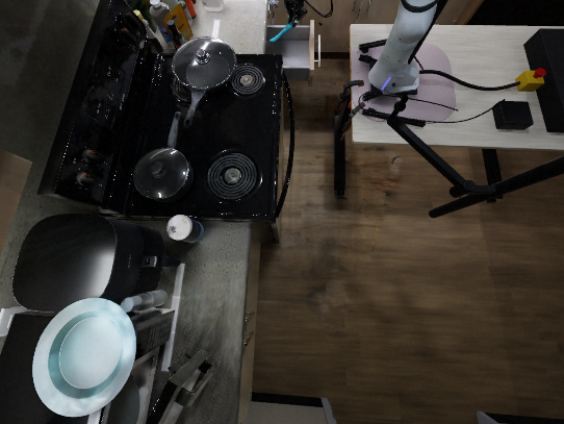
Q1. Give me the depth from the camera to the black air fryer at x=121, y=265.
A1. 73.8 centimetres

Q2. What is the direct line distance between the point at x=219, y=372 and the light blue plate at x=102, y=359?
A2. 37.9 centimetres

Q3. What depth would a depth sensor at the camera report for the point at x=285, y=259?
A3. 183.9 centimetres

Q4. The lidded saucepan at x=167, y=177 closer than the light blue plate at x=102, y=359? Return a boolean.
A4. False

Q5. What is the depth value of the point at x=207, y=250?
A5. 99.5 centimetres

